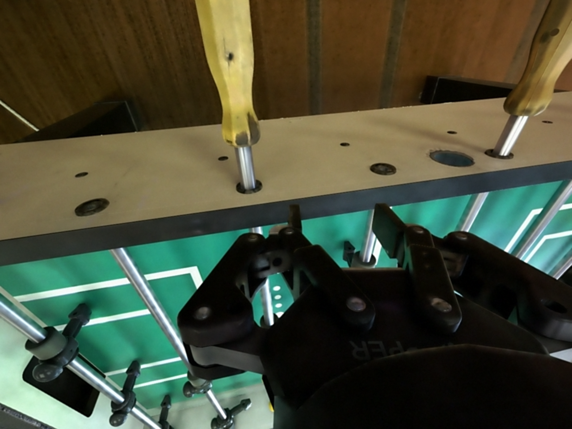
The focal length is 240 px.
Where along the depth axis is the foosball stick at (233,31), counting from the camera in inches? 6.2
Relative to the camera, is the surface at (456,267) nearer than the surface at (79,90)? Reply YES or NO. YES.
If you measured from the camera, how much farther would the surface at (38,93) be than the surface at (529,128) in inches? 17.8
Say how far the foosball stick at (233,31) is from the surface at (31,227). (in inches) 9.1
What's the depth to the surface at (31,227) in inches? 8.1
